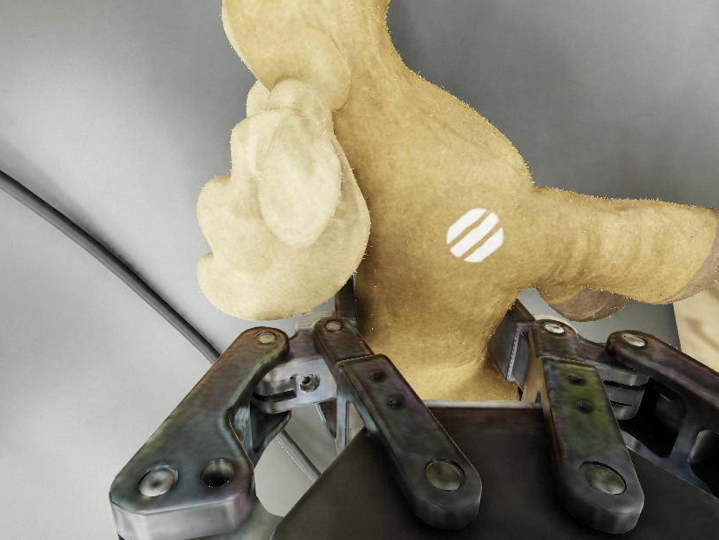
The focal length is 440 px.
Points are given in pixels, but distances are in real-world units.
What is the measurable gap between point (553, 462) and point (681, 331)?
207 mm

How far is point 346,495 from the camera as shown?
7.7 centimetres

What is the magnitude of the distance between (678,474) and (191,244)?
0.647 feet

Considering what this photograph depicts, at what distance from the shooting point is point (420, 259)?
124 mm

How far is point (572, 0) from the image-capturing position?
0.176m

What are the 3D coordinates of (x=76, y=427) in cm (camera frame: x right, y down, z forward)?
(-17.4, 9.7, 26.4)

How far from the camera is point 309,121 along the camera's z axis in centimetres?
8.9

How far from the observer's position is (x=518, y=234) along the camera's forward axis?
123mm

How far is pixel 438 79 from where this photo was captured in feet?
0.608

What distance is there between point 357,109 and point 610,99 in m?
0.139

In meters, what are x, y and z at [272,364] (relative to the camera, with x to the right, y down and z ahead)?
(-0.022, 0.024, 0.111)

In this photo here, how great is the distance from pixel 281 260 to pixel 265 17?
2.19 inches

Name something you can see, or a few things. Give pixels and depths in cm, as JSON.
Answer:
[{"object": "brown plush toy", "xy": [457, 226], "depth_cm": 12.0}]

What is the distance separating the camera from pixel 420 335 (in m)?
0.139

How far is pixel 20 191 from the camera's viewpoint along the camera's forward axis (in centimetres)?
18.3

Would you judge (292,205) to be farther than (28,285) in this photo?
No

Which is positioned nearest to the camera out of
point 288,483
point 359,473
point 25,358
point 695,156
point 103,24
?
point 359,473

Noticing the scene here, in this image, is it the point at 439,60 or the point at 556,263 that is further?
the point at 439,60
